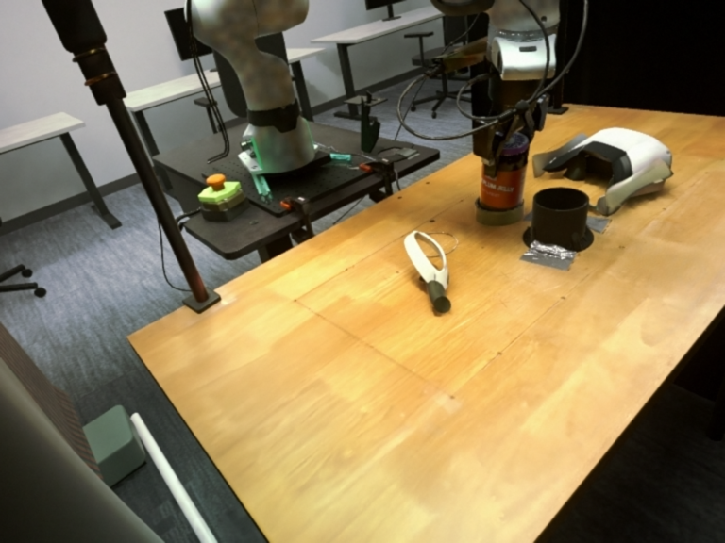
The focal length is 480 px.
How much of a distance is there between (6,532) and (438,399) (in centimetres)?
44.7

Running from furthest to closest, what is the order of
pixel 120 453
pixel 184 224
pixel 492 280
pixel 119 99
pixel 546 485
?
pixel 120 453, pixel 184 224, pixel 492 280, pixel 119 99, pixel 546 485

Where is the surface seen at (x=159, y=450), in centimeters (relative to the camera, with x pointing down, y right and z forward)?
(59.8, -68.0, 161.3)

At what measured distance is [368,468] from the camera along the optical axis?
1.552ft

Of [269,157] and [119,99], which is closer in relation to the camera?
[119,99]

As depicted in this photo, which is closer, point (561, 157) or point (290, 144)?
point (561, 157)

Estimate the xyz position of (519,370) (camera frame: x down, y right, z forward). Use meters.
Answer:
(0.112, 0.177, 0.543)

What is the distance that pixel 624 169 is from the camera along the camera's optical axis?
2.603ft

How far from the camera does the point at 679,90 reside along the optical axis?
1121mm

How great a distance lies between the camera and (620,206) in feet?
2.559

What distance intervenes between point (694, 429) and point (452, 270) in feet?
3.712

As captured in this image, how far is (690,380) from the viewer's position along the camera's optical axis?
1458 mm

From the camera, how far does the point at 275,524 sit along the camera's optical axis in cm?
44.1

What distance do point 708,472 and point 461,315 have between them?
43.56 inches

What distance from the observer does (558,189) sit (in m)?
0.751

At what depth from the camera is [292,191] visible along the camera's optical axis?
1115mm

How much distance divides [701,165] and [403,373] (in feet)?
2.341
